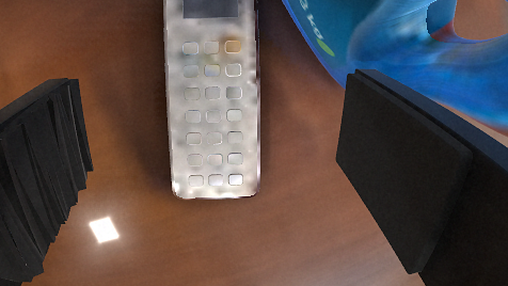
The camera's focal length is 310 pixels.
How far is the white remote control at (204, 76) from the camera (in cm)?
16.2
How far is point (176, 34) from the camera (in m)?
0.156
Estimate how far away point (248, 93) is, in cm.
16.2
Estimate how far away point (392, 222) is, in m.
0.054
